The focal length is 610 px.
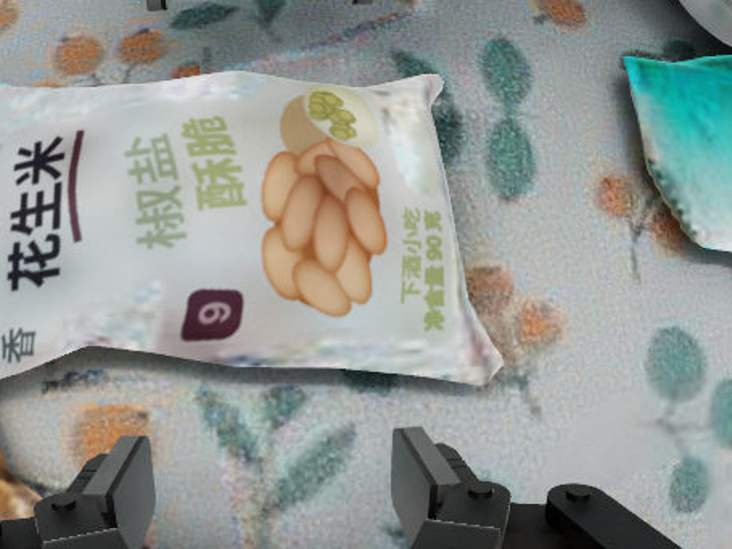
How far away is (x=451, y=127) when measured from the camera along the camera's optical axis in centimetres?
23.2

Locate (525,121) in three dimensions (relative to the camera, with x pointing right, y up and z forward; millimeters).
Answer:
(66, 62, 239)

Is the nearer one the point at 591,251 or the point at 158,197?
the point at 158,197

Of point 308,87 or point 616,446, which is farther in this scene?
point 616,446

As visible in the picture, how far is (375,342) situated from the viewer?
0.578 feet

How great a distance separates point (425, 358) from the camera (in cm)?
18.2

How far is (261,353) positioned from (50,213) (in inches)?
3.00

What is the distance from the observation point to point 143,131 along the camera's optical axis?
16.9 cm

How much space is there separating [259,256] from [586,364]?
0.126m

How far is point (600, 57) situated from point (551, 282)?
4.56 inches

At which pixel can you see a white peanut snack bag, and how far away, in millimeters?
(266,200), 164 millimeters

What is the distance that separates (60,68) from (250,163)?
116 mm

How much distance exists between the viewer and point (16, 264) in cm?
16.2

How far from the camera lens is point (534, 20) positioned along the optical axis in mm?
257

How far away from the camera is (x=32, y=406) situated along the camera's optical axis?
179 millimetres

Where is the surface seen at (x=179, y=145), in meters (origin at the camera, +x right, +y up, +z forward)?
(-0.053, 0.037, 0.167)

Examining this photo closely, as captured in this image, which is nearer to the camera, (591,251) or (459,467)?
(459,467)

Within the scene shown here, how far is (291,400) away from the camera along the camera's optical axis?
19.4 centimetres
